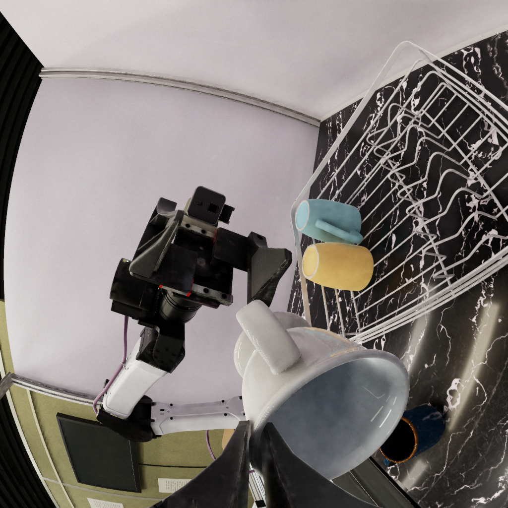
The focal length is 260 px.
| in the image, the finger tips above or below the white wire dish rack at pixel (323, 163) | below |
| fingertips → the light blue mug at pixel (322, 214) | 37.8 cm |
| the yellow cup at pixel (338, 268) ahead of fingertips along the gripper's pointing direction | 28.3 cm |
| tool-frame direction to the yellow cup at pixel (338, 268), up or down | down |
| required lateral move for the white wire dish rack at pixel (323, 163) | right |
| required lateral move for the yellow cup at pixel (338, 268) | right |
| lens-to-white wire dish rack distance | 43.8 cm |
